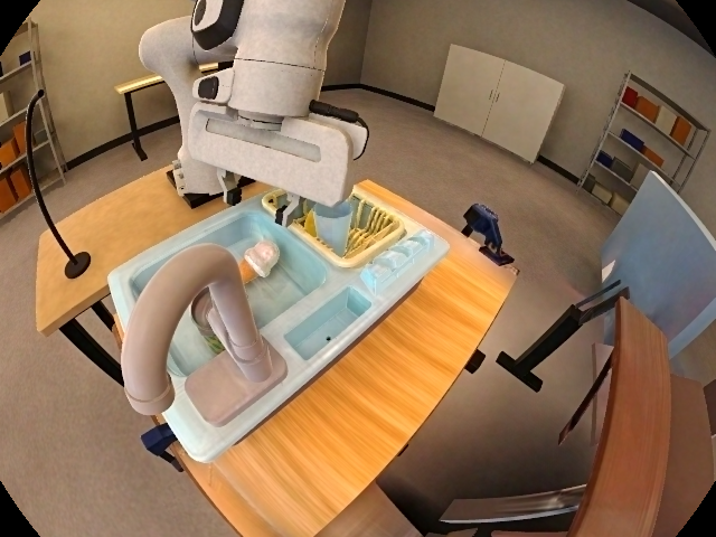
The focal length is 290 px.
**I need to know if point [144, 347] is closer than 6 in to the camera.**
Yes

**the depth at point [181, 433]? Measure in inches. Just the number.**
6.9

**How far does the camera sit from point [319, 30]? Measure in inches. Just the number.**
7.0

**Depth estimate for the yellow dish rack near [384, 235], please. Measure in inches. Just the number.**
16.4

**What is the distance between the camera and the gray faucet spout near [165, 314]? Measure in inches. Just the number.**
3.3

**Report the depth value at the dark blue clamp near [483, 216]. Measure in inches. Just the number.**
19.0

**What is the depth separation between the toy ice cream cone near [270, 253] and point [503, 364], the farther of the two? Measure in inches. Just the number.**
29.5

